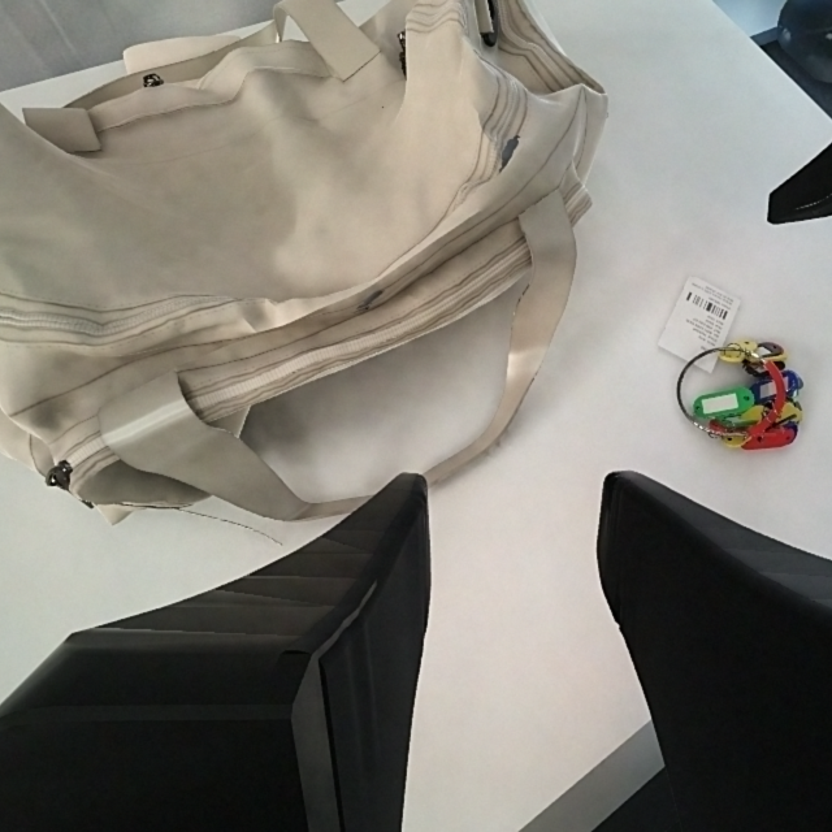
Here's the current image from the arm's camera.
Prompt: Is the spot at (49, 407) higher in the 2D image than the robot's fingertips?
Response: Yes.

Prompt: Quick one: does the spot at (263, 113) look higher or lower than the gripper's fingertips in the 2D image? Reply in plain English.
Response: The spot at (263, 113) is higher in the 2D image.

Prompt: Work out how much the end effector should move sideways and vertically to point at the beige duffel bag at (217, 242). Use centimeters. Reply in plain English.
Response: 16.1 cm to the left and 5.0 cm up, then it's aligned.

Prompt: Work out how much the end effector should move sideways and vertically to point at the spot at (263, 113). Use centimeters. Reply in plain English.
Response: 16.7 cm to the left and 14.2 cm up, then it's aligned.

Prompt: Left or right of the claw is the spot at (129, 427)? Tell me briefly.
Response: Hmm, left.

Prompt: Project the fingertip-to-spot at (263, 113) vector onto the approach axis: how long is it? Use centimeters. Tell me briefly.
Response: Around 34.5 cm forward.

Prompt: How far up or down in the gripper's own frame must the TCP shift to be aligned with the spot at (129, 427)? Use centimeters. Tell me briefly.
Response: The gripper should go 3.0 cm down.

